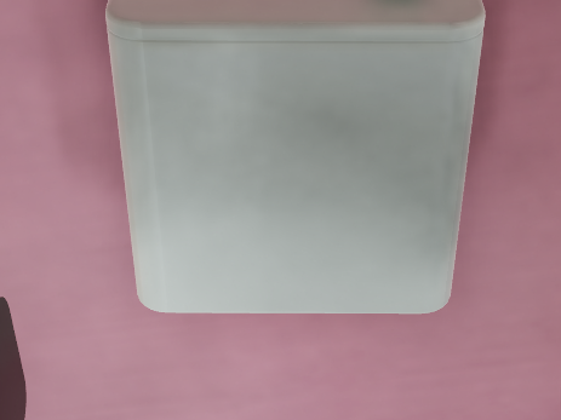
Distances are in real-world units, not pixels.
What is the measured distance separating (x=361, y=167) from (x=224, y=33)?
1.09 inches

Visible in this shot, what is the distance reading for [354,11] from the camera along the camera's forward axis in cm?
14.1

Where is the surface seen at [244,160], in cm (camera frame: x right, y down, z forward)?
(-0.5, -0.7, 15.0)

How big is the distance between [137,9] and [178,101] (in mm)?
13

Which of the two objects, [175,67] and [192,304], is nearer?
[175,67]

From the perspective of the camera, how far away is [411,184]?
152 millimetres

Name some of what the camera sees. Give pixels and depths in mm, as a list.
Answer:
- white plug [241, 162]: 151 mm

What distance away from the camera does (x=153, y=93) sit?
0.14 meters

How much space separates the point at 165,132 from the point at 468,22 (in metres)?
0.04

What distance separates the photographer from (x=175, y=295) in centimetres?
16.5

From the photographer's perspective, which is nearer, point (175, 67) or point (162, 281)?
point (175, 67)

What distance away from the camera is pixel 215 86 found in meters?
0.14

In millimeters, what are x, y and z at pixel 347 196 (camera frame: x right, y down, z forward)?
(10, -2, 154)

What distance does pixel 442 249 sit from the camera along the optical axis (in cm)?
16.0

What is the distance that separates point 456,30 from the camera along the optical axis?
0.14 metres

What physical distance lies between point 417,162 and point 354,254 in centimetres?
1.8

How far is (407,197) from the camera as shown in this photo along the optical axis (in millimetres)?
154
